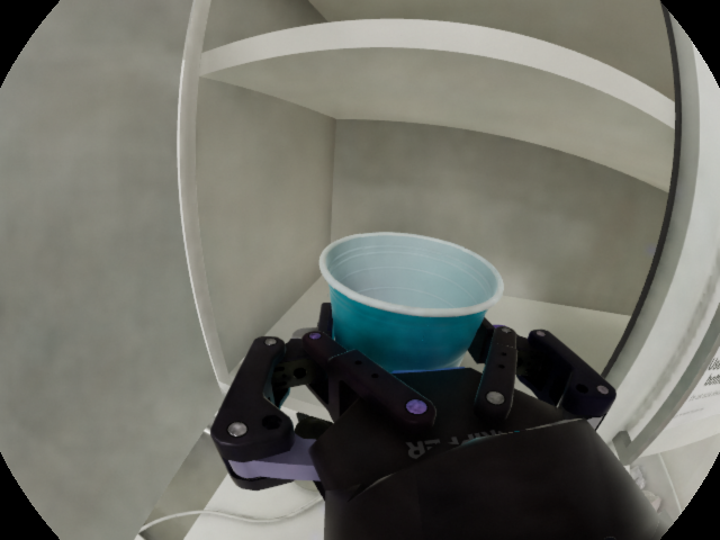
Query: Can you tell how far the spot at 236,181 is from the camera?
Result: Roughly 218 mm.
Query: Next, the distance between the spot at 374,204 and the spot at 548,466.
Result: Roughly 443 mm.
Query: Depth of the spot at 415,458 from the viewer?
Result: 59 mm, roughly.
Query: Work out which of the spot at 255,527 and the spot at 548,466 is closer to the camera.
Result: The spot at 548,466 is in front.
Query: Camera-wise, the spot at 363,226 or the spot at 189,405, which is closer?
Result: I'd say the spot at 189,405.
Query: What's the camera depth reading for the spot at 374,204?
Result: The spot at 374,204 sits about 449 mm away.
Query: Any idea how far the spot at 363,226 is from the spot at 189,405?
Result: approx 372 mm
